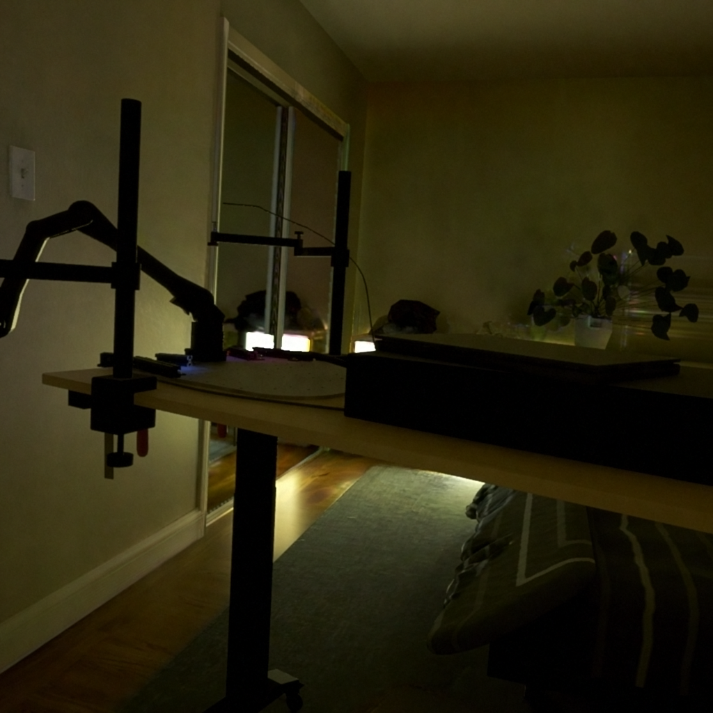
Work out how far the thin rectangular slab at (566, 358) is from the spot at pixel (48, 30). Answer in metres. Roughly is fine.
1.7 meters
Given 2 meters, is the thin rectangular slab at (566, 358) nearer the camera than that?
yep
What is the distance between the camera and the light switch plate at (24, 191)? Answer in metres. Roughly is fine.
1.7 meters
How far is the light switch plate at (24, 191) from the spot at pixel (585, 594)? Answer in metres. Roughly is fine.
1.7 meters
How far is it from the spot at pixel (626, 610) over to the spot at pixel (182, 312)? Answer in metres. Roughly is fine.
1.8 meters
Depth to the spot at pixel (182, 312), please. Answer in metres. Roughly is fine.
2.5 meters
